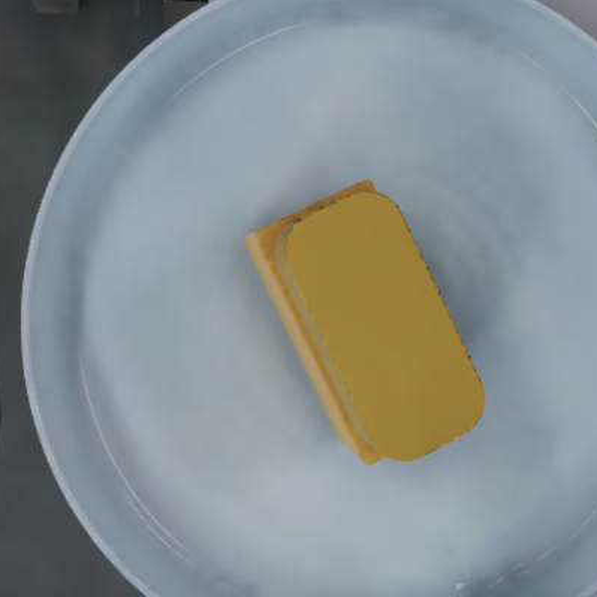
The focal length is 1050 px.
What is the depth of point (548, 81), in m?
0.297
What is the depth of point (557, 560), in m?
0.290
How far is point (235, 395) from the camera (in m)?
0.281
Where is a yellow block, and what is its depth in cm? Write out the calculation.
Pixel: (389, 359)
Opposite edges: (312, 205), (430, 453)
Size in pixels = sqrt((430 - 312)**2 + (453 - 205)**2) = 275 px
Actual size ~ 6.0 cm
Depth = focal length * actual size / size in pixels = 1050 * 6.0 / 275 = 22.9 cm
